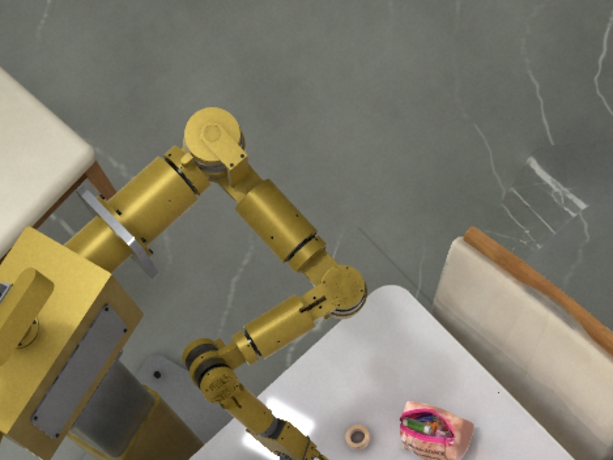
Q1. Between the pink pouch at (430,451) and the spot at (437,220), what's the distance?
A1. 1.15 m

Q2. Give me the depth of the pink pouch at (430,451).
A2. 3.31 m

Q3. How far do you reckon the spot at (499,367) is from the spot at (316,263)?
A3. 0.55 m

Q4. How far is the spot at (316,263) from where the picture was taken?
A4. 3.15 m

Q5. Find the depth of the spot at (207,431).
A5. 4.26 m

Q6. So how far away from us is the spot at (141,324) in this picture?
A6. 4.39 m

